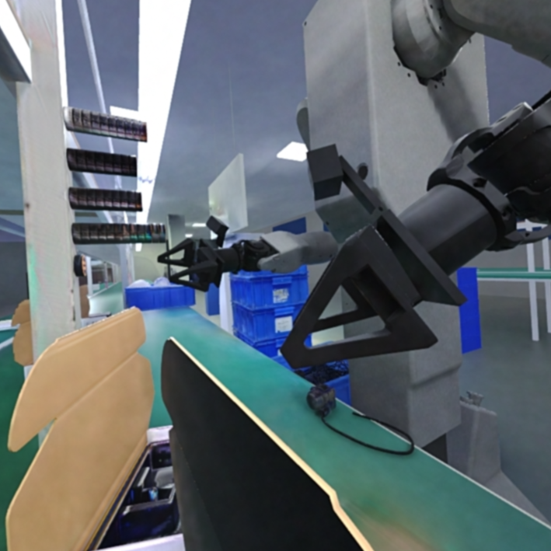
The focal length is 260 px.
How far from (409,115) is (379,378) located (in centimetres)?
49.8

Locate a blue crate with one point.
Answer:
(257, 289)

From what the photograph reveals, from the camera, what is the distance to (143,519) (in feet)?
0.997

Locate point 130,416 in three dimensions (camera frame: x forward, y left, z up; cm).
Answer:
(35.7, 18.3, -17.9)

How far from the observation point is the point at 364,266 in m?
0.132

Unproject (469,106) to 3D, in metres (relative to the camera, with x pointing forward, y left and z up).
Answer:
(0.531, -0.420, 0.366)

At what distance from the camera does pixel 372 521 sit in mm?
298

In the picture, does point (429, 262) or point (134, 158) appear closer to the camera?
point (429, 262)

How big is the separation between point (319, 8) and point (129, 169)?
0.505 m

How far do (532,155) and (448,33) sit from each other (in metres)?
0.427

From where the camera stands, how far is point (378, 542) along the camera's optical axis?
10.84 inches

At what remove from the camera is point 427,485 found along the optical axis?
33.3cm

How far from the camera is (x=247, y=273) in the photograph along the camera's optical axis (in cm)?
144.7

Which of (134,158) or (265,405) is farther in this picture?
(265,405)

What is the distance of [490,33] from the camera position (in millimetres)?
366

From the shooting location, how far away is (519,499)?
62.9cm

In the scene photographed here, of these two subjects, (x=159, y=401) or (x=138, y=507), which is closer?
(x=138, y=507)

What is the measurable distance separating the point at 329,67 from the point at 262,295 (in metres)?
1.059
